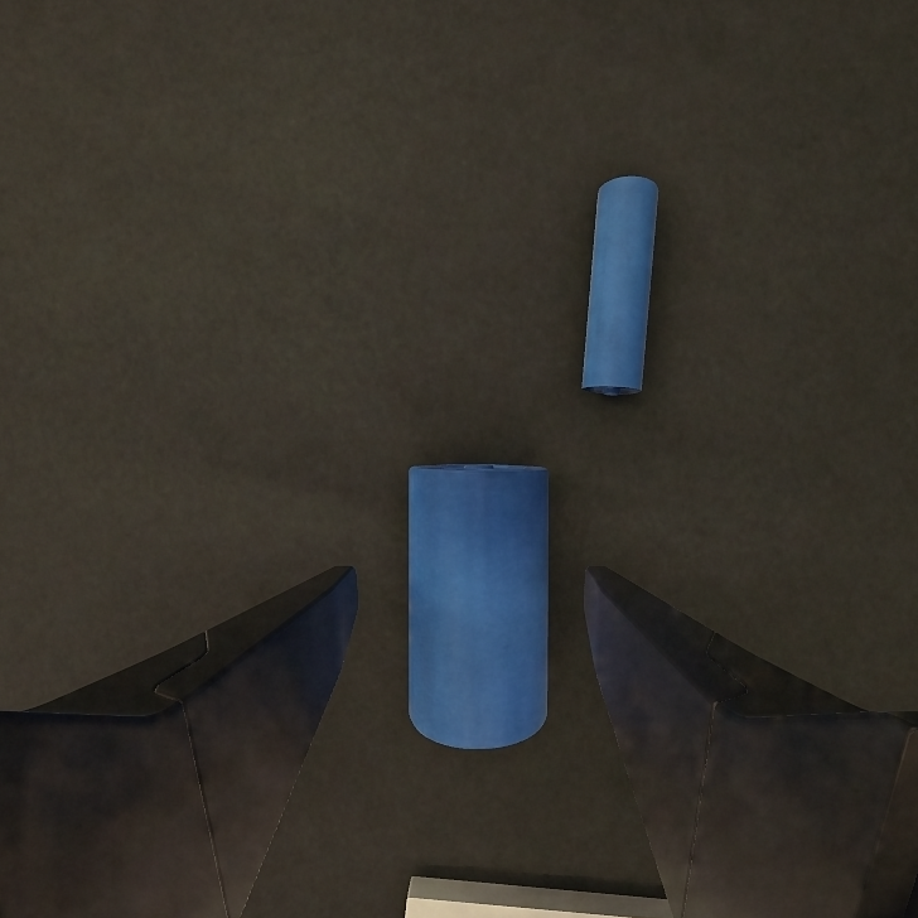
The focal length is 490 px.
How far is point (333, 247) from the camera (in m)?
0.129
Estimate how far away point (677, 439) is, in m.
0.131
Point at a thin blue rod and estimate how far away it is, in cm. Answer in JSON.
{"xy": [622, 294], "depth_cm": 11.6}
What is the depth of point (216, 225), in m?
0.129
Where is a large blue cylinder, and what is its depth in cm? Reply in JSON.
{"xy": [503, 694], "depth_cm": 10.1}
